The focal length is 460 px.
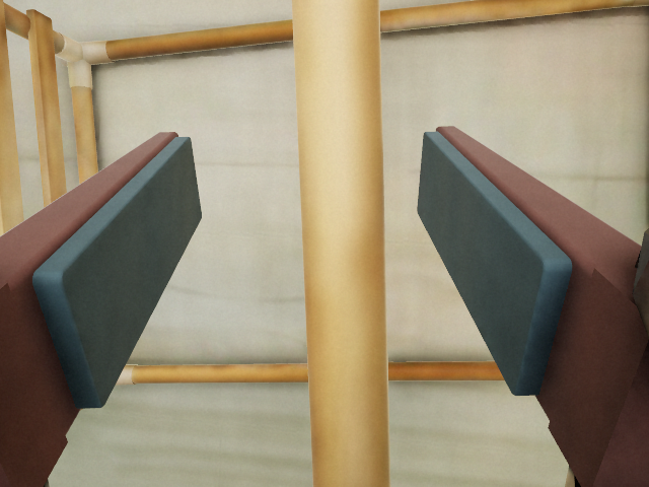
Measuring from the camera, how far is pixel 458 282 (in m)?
0.079

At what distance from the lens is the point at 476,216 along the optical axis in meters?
0.069

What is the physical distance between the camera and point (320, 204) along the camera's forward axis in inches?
3.52

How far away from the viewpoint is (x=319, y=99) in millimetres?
87

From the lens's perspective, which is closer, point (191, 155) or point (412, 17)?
point (191, 155)

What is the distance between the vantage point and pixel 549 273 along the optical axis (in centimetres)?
4.9

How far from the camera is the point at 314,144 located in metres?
0.089

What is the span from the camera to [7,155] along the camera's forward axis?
334 mm

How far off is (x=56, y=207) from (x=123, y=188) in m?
0.011

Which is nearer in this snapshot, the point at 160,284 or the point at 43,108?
the point at 160,284

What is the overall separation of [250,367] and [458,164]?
0.397m

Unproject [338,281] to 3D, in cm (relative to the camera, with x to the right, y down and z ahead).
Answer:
(0.3, 0.7, 9.0)

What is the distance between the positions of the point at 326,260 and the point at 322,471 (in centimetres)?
4.5

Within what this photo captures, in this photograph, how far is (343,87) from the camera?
0.282 ft

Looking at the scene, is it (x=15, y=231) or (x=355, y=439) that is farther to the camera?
(x=355, y=439)

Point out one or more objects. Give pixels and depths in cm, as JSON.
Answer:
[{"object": "wooden slatted shelf rack", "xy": [341, 103], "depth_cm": 8.6}]

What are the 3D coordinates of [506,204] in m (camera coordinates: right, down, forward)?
(0.025, -0.005, 0.063)

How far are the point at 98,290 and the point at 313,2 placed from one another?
2.49 inches
